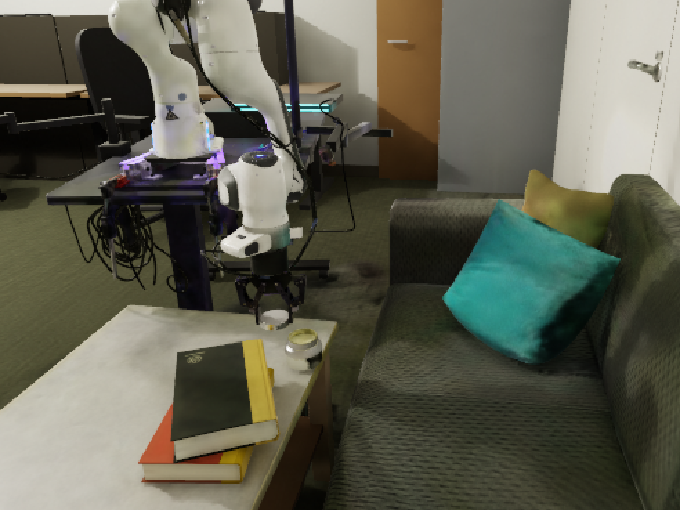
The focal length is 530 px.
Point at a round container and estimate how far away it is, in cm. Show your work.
Pixel: (299, 353)
Edges: (303, 328), (303, 370)
Size in pixels = 370 - 328 = 42 px
Real size ≈ 8.9 cm
Distance = focal length × real size / size in pixels = 530 × 8.9 / 42 = 112.3 cm
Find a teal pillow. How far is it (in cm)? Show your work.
Pixel: (539, 290)
Edges: (467, 259), (588, 320)
Size in pixels = √((588 - 467)² + (320 - 259)²) = 136 px
Real size ≈ 29.1 cm
Distance = focal length × real size / size in pixels = 530 × 29.1 / 136 = 113.4 cm
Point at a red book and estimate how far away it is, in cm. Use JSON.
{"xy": [192, 473], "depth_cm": 83.0}
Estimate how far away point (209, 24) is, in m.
0.950
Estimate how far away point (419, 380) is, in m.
1.091
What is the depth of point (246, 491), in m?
0.817
